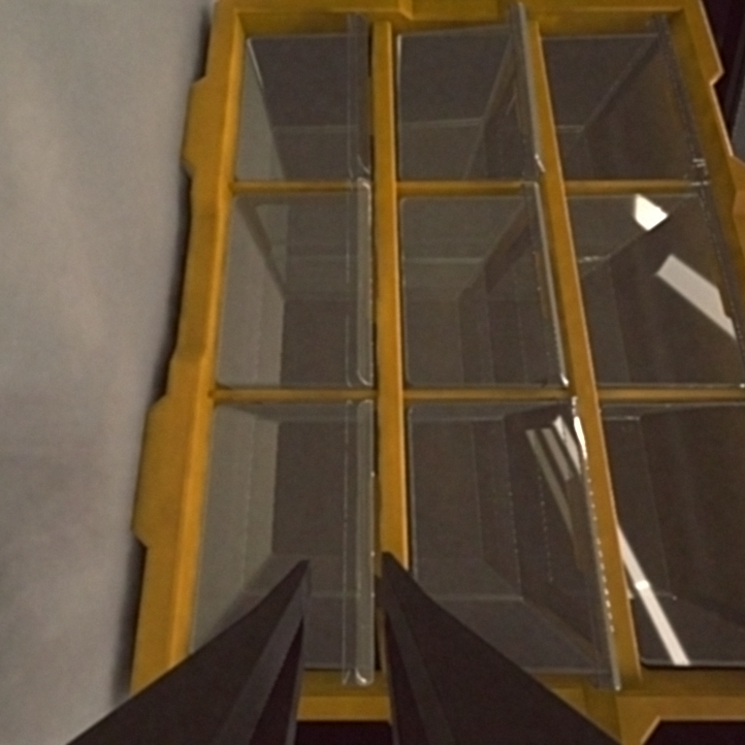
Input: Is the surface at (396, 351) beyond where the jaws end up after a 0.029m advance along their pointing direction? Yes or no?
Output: Yes.
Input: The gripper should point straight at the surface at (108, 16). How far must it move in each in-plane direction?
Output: It needs 0.094m to the left and 0.196m up.
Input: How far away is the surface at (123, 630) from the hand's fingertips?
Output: About 0.110m straight-line.
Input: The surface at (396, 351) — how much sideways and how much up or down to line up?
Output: Move 0.023m to the right and 0.063m up.
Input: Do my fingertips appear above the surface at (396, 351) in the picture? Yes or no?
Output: No.
